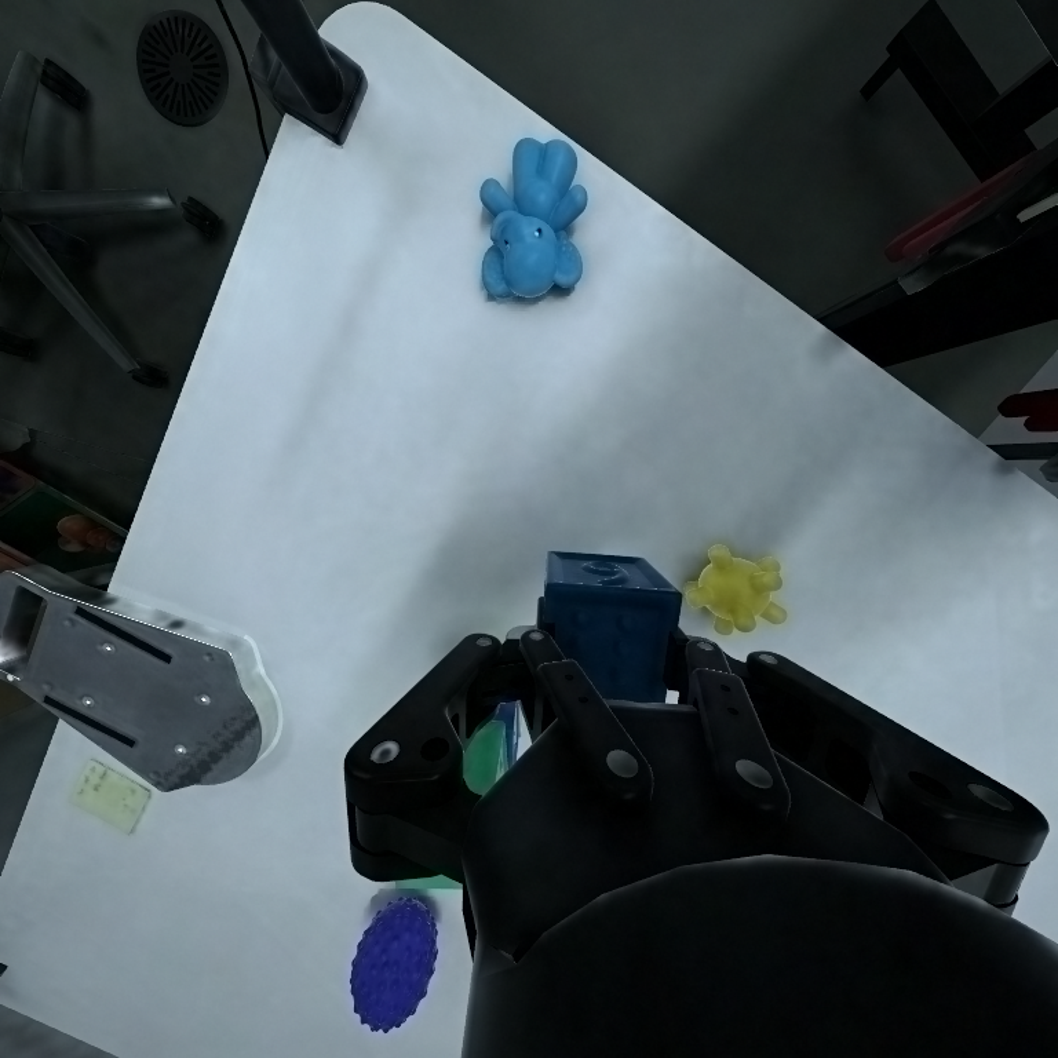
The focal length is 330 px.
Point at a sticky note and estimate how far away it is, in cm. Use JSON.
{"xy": [99, 795], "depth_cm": 37.1}
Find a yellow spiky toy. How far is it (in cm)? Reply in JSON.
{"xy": [737, 595], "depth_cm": 24.3}
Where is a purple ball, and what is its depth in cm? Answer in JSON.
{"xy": [397, 933], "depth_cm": 33.5}
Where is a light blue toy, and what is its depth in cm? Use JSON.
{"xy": [537, 234], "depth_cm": 22.0}
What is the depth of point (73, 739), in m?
0.359
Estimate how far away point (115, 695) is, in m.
0.321
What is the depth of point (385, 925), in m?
0.341
